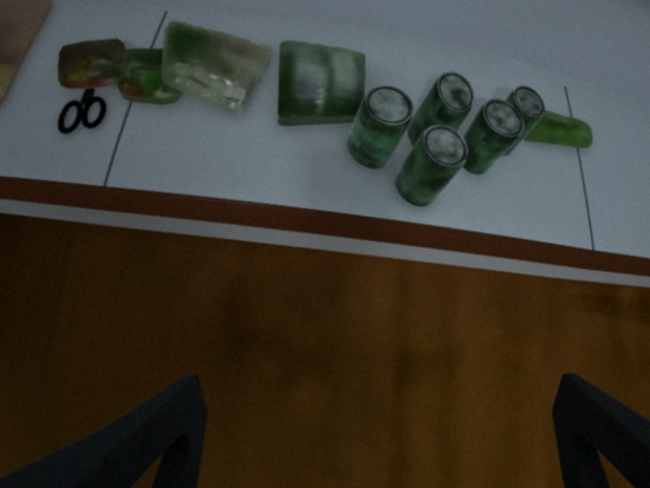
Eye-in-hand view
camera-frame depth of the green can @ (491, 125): 0.602 m
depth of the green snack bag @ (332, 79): 0.671 m
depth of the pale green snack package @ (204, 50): 0.651 m
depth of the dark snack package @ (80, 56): 0.629 m
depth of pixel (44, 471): 0.068 m
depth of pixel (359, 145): 0.639 m
